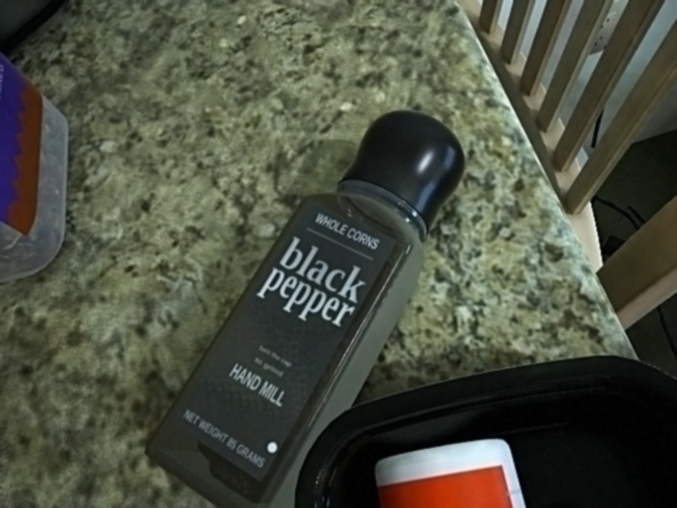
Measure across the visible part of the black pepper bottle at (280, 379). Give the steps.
True size ~ 13.5 cm
Edge pixels: (205, 498), (397, 195)
Size in the image = sqrt((397 - 205)**2 + (498 - 195)**2) = 359 px
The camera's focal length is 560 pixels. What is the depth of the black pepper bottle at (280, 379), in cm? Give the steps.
Depth = focal length * true size / size in the image = 560 * 13.5 / 359 = 21.1 cm
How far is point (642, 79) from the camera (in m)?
0.371
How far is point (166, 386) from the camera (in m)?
0.263
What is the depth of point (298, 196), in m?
0.291
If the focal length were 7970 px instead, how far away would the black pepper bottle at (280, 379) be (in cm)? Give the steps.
Depth = focal length * true size / size in the image = 7970 * 13.5 / 359 = 299.7 cm
